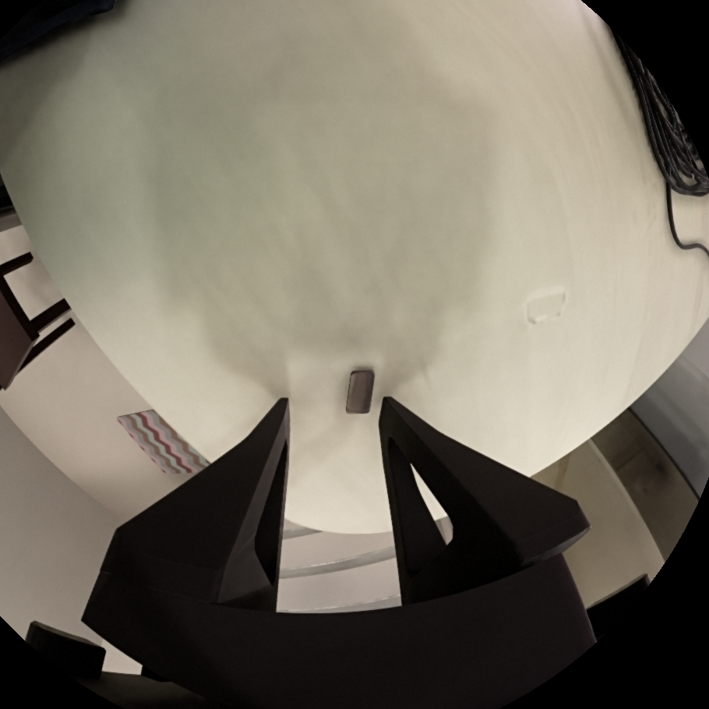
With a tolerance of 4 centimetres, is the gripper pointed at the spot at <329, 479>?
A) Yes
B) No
B) No

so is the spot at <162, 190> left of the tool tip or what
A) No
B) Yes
B) Yes

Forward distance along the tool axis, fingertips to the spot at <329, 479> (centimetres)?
0.7 centimetres

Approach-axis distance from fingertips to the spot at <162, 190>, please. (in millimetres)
5 millimetres

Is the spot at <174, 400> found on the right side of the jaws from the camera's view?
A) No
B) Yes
A) No

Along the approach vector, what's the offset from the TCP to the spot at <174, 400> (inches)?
0.3 inches

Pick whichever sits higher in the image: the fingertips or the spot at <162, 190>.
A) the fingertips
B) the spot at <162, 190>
B) the spot at <162, 190>

